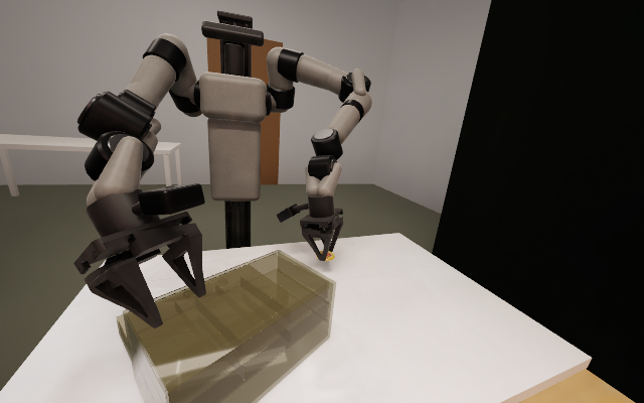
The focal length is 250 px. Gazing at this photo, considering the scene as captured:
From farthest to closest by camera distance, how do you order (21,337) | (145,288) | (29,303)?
(29,303) > (21,337) > (145,288)

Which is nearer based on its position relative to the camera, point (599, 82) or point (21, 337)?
point (599, 82)

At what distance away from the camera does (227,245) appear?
105.8 centimetres

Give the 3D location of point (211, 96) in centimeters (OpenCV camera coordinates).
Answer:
(-33.2, -31.6, 75.4)

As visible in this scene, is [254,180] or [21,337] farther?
[21,337]

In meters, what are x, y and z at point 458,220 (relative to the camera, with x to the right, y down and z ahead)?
(0.765, 0.104, 1.405)

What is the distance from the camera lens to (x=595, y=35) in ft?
3.044

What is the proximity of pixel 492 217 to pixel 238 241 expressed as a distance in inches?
48.87

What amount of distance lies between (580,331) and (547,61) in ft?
3.678

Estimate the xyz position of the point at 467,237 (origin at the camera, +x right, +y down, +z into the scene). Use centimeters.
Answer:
(79.6, 19.6, 137.1)

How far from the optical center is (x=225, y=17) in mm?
816

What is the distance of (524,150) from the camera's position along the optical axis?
3.717ft

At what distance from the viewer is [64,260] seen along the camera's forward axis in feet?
4.952

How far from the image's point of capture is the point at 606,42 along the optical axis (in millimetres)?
914

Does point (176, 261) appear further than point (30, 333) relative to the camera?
No

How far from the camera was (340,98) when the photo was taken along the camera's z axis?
75.7 centimetres

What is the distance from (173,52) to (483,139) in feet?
4.409

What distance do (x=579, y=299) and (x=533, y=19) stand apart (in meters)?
1.184

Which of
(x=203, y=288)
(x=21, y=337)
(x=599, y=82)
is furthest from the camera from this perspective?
(x=21, y=337)

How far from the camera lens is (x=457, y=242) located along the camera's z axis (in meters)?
1.417

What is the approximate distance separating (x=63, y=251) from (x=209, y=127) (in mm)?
1610

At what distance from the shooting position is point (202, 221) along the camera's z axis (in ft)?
7.358

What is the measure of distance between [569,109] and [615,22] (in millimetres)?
295
